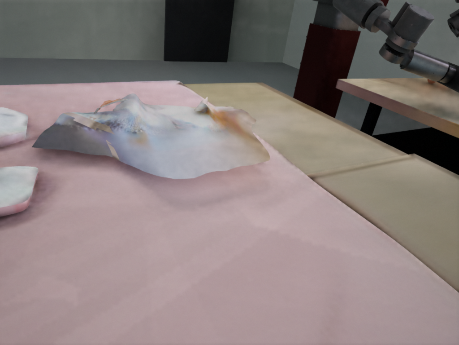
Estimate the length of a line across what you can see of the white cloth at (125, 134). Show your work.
Real size ≈ 25.4 cm
Edge pixels: (43, 130), (259, 141)
Apparent size = √((259 − 43)² + (141 − 130)²) = 216 px
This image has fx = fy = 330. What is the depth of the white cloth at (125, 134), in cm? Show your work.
Distance = focal length × real size / apparent size = 330 × 25.4 / 216 = 38.8 cm
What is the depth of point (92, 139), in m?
0.390
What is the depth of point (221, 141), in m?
0.405
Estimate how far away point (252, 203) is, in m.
0.331
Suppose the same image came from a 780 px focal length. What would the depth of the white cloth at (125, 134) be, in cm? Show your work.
Distance = focal length × real size / apparent size = 780 × 25.4 / 216 = 91.7 cm
